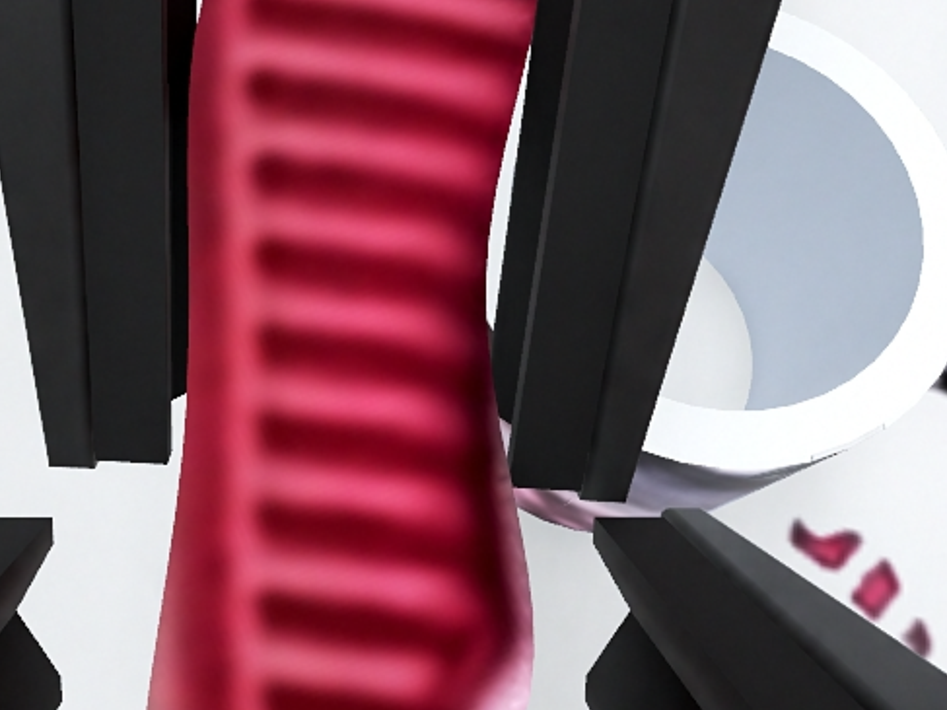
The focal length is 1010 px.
The axial distance from the jaws to the point at (743, 413) is 6 cm.
The distance between the lens and the point at (786, 26) is 20 cm.
Aiming the tool tip at the point at (786, 26) without moving forward requires 9 cm to the right and 8 cm up.
In the wrist camera view, aligning the jaws with the point at (743, 413) takes a move of 7 cm to the right and 1 cm up.
For alignment with the point at (710, 465), the direction of travel is right.
